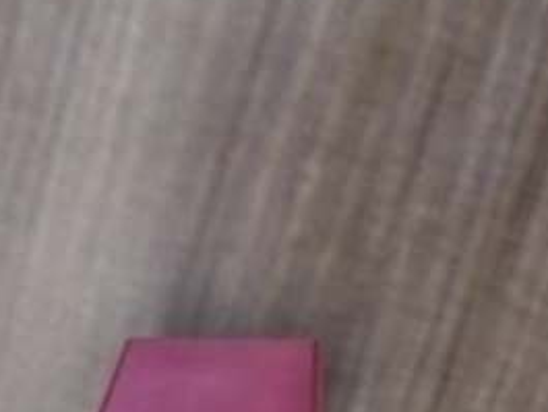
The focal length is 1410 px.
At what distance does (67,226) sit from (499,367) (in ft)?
0.237

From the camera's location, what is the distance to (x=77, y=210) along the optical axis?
220 millimetres

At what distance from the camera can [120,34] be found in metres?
0.212

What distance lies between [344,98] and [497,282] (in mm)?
38

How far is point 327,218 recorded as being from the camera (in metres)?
0.219

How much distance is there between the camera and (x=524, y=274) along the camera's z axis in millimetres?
220

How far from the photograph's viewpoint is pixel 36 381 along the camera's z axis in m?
0.227

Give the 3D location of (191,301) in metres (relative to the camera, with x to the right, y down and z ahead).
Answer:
(-0.013, 0.015, 0.223)

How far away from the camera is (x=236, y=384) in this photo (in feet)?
0.622

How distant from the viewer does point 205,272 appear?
8.73 inches

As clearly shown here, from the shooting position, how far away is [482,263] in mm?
220

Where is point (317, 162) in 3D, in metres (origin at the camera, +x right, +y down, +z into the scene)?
(0.007, -0.007, 0.216)

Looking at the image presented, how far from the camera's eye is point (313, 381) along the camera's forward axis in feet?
0.625

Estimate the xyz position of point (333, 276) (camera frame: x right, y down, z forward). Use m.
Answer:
(0.009, 0.011, 0.221)
